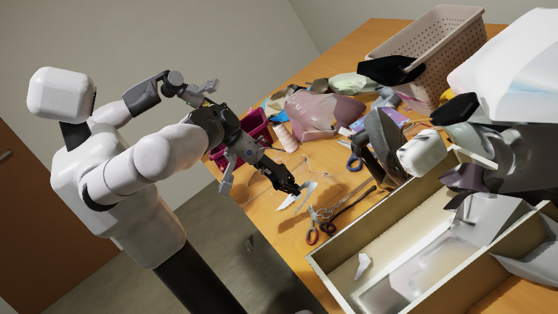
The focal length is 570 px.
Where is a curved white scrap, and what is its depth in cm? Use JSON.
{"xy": [309, 184], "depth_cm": 143.8}
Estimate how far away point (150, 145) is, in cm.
103.2
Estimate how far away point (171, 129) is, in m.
1.105
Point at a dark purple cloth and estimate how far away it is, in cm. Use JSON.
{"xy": [461, 179], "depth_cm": 110.4}
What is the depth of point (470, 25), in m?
1.478
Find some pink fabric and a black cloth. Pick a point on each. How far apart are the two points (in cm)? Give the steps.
Pink fabric: at (312, 108), depth ≈ 184.7 cm
Black cloth: at (384, 75), depth ≈ 151.0 cm
Gap across the image ≈ 18.2 cm
Depth gap = 184.7 - 151.0 = 33.7 cm
Total distance = √(gap across the image² + depth gap²) = √(18.2² + 33.7²) = 38.3 cm
